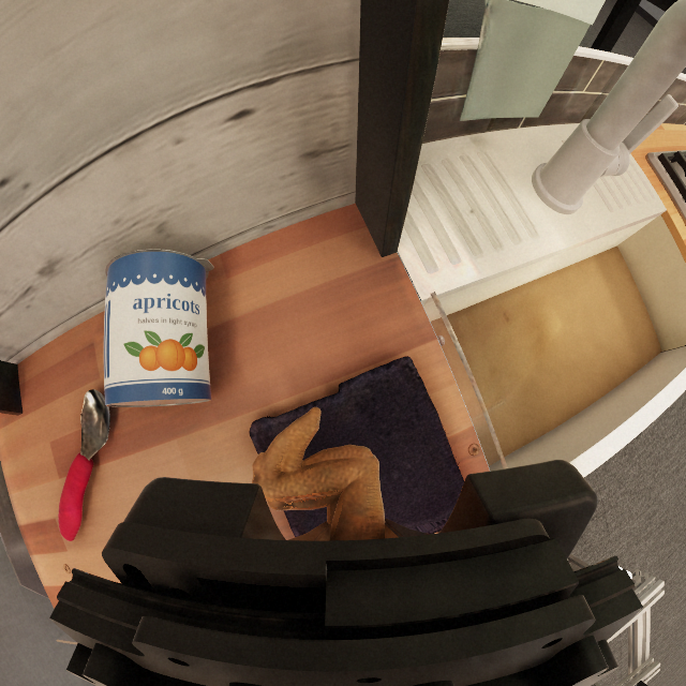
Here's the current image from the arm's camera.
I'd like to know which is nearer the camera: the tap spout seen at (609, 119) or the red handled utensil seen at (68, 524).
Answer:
the tap spout
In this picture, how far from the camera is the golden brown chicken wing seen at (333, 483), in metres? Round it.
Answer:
0.13 metres
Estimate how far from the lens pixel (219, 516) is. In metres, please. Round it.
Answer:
0.04 metres
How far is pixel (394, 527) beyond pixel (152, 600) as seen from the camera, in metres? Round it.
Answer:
0.08 metres
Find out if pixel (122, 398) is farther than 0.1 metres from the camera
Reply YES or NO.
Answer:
YES
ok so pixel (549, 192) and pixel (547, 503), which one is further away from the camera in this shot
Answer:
pixel (549, 192)
